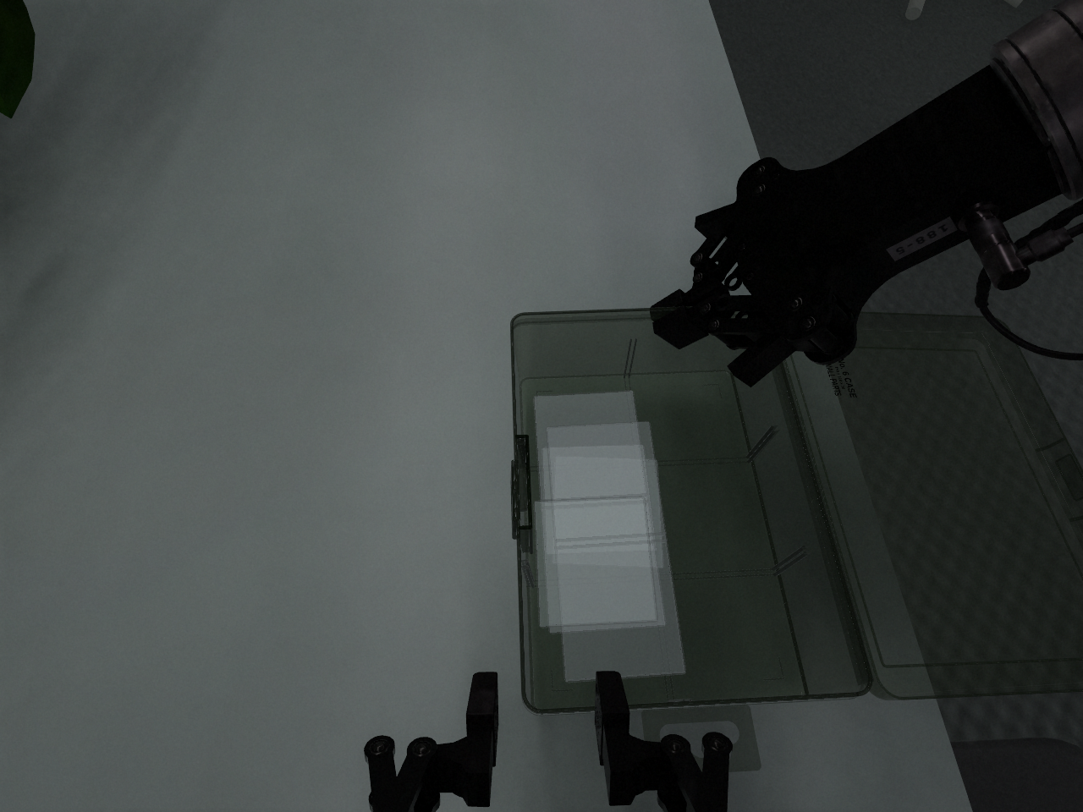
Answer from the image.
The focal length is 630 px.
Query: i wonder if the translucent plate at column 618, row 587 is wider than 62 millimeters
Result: No
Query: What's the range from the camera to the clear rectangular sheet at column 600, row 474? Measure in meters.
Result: 0.279 meters
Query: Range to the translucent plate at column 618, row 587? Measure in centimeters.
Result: 25.8 centimeters
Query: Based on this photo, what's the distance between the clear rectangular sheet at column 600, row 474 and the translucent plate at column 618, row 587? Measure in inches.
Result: 1.9 inches
